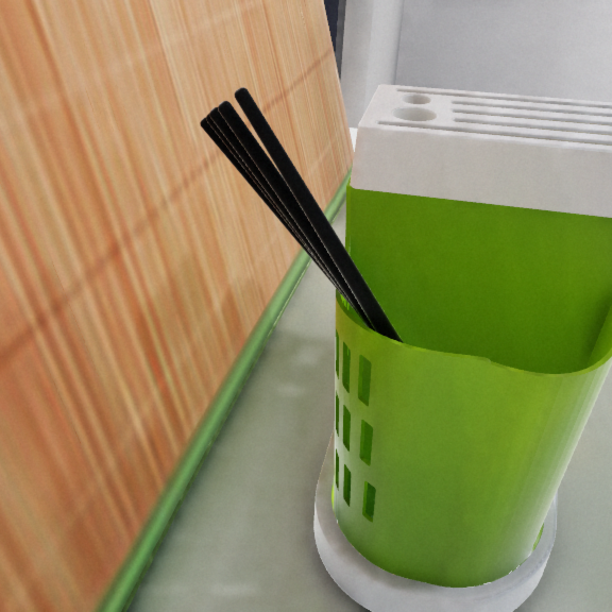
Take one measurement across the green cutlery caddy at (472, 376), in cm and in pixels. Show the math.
True span ~ 15.9 cm
Edges: (442, 586), (498, 205)
Span in pixels = sqrt((498 - 442)**2 + (586 - 205)**2) = 385 px
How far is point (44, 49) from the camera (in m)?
0.29
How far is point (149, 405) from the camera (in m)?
0.35
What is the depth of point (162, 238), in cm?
37.2
